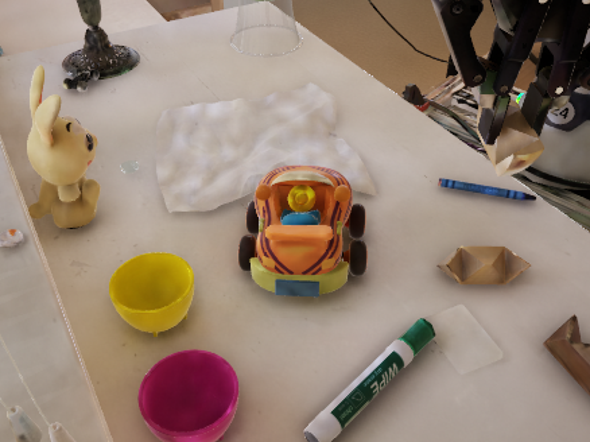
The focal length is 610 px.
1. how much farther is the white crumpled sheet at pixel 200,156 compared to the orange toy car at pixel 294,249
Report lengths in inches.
6.2 in
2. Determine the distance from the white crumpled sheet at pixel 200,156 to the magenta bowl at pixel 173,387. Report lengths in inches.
10.3 in
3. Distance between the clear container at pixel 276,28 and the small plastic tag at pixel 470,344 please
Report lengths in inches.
19.0 in
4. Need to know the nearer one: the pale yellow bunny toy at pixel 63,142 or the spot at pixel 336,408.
the spot at pixel 336,408
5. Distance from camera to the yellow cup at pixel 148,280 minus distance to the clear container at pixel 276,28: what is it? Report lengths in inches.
-11.7 in
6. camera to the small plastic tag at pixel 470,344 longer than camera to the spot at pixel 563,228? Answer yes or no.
no
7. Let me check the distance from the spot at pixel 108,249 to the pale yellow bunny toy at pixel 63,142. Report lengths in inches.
3.7 in
